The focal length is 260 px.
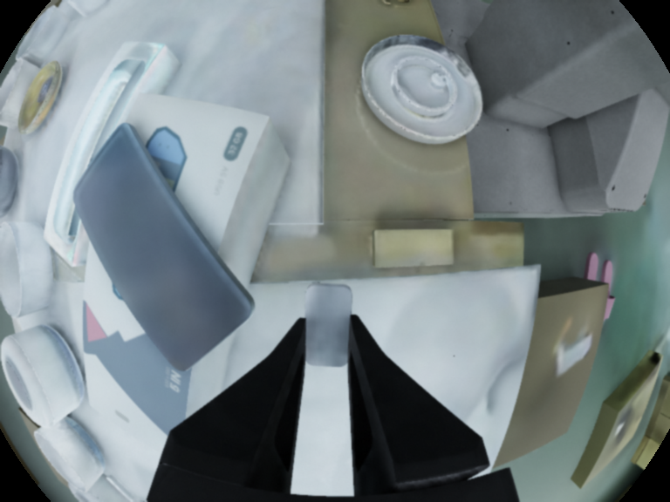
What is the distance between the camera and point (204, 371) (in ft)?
0.528

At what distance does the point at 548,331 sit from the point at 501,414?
360 mm

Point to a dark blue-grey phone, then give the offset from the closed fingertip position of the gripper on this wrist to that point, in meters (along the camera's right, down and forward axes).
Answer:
(115, 189), offset (-0.130, -0.070, 0.006)

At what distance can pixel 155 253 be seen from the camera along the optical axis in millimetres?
120

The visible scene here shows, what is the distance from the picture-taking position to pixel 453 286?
23.9 cm

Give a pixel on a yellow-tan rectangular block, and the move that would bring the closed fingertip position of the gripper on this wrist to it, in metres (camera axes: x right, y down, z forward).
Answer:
(388, 242), offset (0.050, -0.040, 0.116)

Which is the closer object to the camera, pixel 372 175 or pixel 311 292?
pixel 311 292

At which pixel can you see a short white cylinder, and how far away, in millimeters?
(61, 359), 192 millimeters

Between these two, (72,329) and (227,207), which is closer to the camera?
(227,207)

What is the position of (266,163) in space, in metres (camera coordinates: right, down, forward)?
(-0.043, -0.056, 0.155)

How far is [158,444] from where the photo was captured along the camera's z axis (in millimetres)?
137

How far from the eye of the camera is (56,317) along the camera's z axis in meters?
0.223

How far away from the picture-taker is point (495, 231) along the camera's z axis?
0.242 meters

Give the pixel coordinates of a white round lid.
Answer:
[404, 86]

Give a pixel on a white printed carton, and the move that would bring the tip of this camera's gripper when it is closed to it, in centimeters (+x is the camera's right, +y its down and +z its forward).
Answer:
(235,175), offset (-5.0, -7.3, 1.7)

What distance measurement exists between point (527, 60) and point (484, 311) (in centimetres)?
32.9

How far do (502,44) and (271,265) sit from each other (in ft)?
1.454

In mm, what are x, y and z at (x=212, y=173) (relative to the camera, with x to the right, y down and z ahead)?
(-66, -42, 127)

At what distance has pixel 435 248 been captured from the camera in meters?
0.229

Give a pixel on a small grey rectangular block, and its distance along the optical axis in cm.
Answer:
(335, 306), 10.6 cm

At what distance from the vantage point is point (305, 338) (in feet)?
0.352

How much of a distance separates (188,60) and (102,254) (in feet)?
0.798
